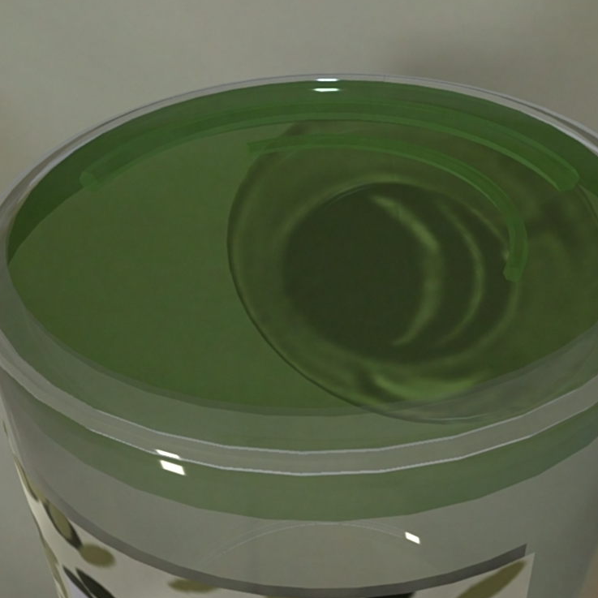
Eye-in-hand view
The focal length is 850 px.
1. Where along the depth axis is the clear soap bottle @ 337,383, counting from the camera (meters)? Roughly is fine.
0.07m
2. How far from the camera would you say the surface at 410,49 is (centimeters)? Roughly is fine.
12cm
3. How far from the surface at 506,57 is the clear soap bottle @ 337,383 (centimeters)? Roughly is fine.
7cm
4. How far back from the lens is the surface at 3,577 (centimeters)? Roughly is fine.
23cm
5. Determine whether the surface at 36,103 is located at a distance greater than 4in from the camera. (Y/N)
Y
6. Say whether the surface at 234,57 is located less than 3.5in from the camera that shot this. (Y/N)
N
